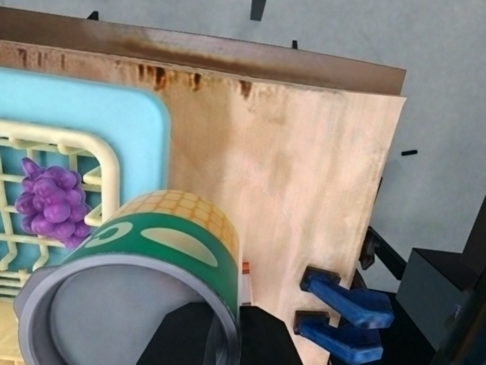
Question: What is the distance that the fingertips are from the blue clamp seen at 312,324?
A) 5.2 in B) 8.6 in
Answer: B) 8.6 in

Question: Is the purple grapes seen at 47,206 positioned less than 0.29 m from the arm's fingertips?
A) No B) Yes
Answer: B) Yes

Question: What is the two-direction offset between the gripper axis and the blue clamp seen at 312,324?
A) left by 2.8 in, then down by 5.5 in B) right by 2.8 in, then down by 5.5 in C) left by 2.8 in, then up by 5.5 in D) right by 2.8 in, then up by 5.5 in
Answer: B) right by 2.8 in, then down by 5.5 in

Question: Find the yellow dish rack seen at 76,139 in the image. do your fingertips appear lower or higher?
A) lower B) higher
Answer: A) lower

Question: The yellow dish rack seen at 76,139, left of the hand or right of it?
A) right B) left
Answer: B) left

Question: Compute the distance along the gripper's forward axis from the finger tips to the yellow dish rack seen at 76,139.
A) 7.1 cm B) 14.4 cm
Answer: A) 7.1 cm

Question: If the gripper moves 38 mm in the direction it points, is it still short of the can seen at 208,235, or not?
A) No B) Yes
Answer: A) No

